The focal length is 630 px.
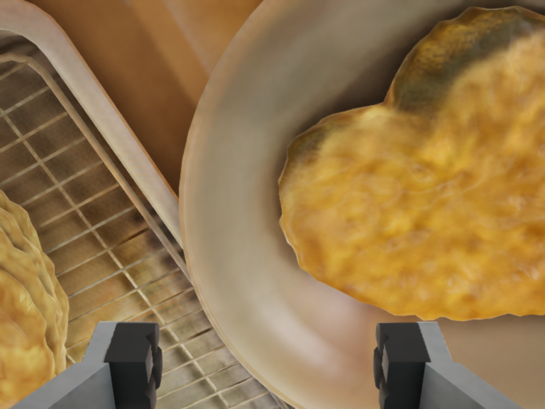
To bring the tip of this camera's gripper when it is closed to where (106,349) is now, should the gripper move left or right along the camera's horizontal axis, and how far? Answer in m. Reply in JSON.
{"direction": "left", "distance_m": 0.037}

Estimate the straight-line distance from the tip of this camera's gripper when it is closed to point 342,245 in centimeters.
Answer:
8.4

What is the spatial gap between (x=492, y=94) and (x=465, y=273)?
73mm

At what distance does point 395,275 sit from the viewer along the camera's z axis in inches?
9.88

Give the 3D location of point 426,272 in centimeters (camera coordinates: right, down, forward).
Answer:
(6.1, 2.7, 24.9)

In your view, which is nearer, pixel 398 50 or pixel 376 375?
pixel 376 375

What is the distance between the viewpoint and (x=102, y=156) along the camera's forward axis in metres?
0.260

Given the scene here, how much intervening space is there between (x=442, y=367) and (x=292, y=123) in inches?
4.62

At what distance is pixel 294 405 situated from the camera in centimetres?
26.2

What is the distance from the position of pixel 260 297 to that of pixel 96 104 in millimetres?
97

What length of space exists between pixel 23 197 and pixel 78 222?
26 millimetres

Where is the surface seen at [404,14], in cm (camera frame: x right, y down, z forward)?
(4.5, -6.4, 21.5)

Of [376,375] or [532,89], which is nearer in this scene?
[376,375]

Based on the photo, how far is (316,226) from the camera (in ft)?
0.778

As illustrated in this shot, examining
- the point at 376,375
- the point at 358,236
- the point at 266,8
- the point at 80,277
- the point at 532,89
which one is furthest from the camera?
the point at 80,277

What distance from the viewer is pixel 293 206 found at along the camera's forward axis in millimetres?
234

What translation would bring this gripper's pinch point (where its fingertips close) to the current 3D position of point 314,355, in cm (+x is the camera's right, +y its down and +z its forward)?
(1.9, 2.8, 10.3)

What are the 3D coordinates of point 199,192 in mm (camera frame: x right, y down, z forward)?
(-26, -4, 223)

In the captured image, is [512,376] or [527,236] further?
[512,376]

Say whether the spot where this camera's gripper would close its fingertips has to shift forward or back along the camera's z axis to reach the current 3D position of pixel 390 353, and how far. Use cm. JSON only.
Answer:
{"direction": "back", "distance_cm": 1.8}

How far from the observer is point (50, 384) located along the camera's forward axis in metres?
0.134

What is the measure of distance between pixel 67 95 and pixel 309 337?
0.141 meters

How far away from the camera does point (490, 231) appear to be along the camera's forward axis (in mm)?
241

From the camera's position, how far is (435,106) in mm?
218

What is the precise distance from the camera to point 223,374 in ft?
1.073

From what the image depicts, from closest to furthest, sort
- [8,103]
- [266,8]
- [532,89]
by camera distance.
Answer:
[266,8] → [532,89] → [8,103]

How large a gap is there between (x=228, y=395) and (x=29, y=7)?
0.214m
